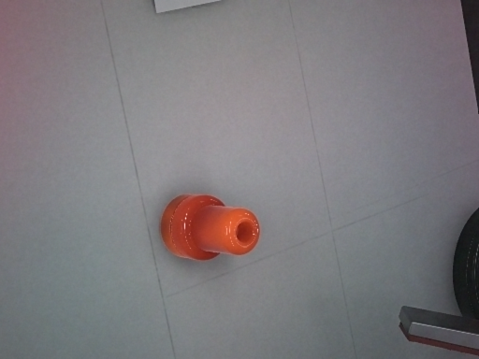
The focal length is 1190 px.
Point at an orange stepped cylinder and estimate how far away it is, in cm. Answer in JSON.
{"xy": [206, 238], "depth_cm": 44.8}
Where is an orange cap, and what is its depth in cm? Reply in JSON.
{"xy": [164, 222], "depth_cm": 46.3}
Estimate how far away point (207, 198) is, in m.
0.461
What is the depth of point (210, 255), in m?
0.462
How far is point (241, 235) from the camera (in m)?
0.450
